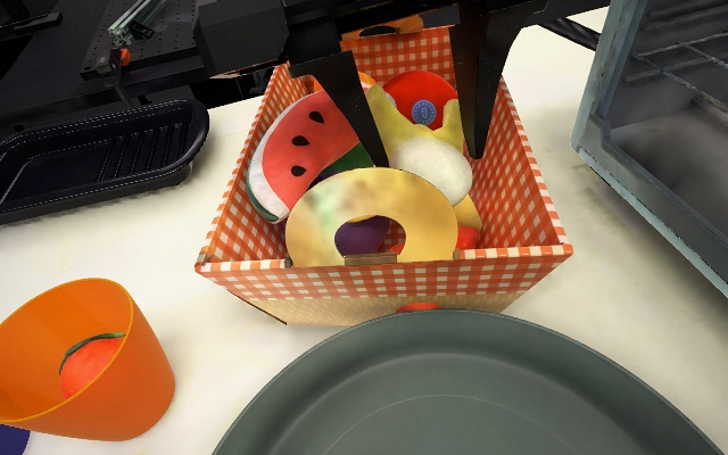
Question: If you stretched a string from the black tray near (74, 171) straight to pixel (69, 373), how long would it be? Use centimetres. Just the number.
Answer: 31.8

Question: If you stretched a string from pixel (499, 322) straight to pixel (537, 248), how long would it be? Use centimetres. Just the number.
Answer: 6.5

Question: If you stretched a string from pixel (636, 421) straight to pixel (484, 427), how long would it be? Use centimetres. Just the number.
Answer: 7.4

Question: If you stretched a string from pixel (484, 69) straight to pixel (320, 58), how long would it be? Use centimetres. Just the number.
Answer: 8.1

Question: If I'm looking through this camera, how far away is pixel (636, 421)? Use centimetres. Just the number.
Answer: 20.1

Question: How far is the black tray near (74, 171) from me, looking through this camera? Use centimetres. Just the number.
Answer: 45.1

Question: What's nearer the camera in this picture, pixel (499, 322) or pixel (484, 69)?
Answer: pixel (484, 69)

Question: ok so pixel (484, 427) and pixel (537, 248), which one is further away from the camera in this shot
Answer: pixel (484, 427)

